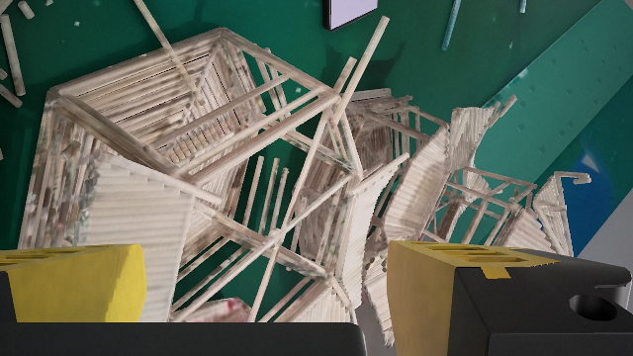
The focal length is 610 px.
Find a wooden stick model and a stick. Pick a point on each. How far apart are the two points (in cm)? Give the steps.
Wooden stick model: pixel (92, 172), depth ~ 27.6 cm
Stick: pixel (192, 88), depth ~ 43.4 cm
Gap across the image ~ 6.2 cm
Depth gap = 43.4 - 27.6 = 15.8 cm
Straight-line distance = sqrt(gap across the image**2 + depth gap**2) = sqrt(6.2**2 + 15.8**2) = 17.0 cm
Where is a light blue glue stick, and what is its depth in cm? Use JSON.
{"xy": [452, 19], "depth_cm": 72.5}
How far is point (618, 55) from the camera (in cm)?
113.4
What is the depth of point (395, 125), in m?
0.576
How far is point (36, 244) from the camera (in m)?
0.390
